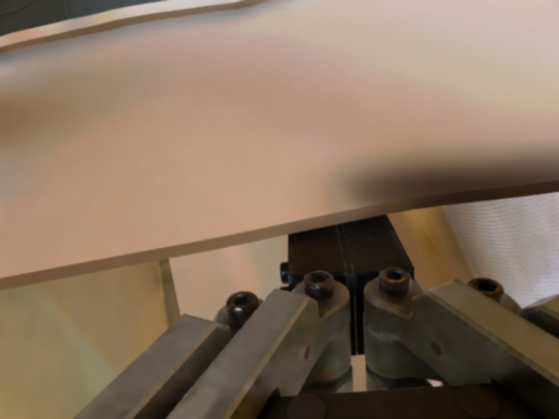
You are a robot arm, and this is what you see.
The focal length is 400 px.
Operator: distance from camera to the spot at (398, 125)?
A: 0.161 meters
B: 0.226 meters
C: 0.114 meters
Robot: C: 0.114 meters
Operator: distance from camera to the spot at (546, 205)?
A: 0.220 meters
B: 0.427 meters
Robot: A: 0.220 meters
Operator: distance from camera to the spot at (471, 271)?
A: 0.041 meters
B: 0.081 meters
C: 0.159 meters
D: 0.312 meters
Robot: D: 0.312 meters
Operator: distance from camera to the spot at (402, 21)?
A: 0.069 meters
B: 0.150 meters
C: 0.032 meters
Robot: B: 0.150 meters
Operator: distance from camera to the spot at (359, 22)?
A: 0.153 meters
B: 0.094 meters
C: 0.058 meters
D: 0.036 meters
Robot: A: 0.153 meters
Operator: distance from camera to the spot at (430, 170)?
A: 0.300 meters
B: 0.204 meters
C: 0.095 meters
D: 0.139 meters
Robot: C: 0.095 meters
